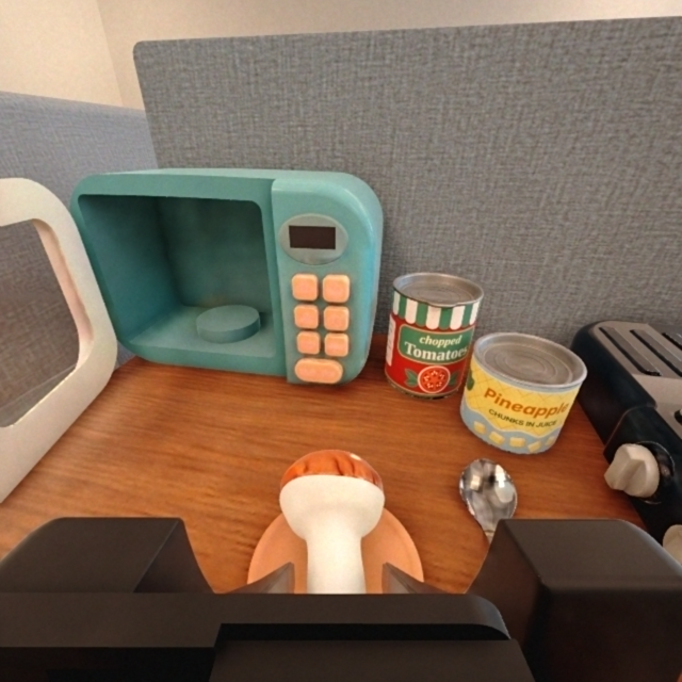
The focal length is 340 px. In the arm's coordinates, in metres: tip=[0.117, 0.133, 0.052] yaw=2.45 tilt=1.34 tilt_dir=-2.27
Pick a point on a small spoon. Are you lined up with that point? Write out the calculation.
Small spoon: at (486, 480)
Where the gripper would land if it went straight down: (338, 579)
Offset right in the image ≈ 0.086 m
Offset up in the image ≈ 0.057 m
Image right, in the arm's axes = (cos(yaw), sin(yaw)) = (cos(2.45), sin(2.45)) = (-0.770, 0.638)
Image up, in the arm's axes = (-sin(yaw), cos(yaw)) = (-0.638, -0.770)
Move = offset right × image right + offset up × image up = 0.086 × (-0.770, 0.638) + 0.057 × (-0.638, -0.770) = (-0.103, 0.011) m
New position = tip + move = (0.117, 0.133) + (-0.103, 0.011) = (0.014, 0.144) m
Length of the move = √((-0.103)² + 0.011²) = 0.104 m
Lined up (within 0.02 m)? 0.104 ≥ 0.02, so no
